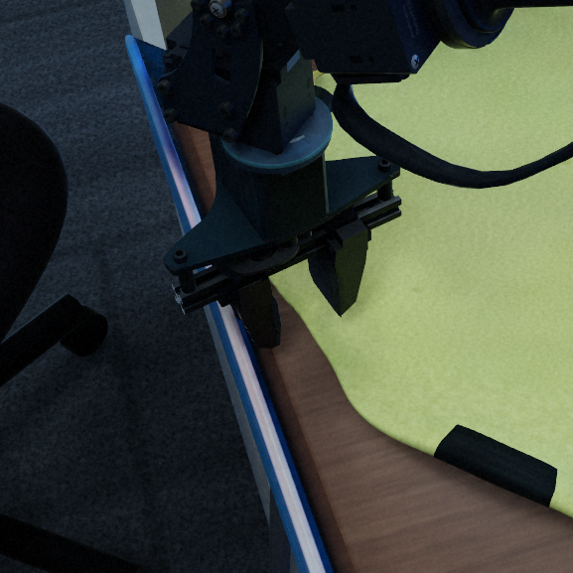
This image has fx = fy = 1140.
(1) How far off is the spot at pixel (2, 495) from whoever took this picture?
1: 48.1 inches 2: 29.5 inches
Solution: 1
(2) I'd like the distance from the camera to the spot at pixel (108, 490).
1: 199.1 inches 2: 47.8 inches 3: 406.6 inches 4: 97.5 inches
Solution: 2
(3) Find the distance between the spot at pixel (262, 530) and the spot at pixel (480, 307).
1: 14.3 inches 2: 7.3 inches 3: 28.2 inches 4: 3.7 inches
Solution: 3
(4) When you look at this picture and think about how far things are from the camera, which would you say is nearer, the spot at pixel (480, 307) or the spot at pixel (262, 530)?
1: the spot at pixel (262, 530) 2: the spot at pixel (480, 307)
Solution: 2
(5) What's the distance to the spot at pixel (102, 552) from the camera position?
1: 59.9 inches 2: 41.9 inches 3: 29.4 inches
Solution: 2
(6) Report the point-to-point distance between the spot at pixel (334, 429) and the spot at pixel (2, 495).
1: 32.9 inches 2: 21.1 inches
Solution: 1
